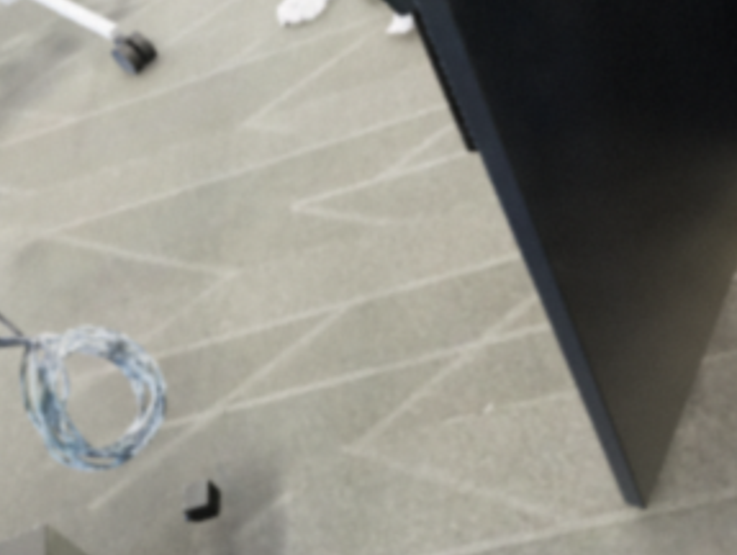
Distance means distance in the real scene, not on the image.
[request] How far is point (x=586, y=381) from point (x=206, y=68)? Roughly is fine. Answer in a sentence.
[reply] The real-world distance between point (x=586, y=381) and point (x=206, y=68) is approximately 110 centimeters.
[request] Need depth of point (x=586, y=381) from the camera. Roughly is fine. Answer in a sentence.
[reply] Relative to the camera, point (x=586, y=381) sits at a depth of 72 centimeters.
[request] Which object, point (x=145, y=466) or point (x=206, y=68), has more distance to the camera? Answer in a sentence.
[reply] Comparing point (x=145, y=466) with point (x=206, y=68), the object at greater depth is point (x=206, y=68).
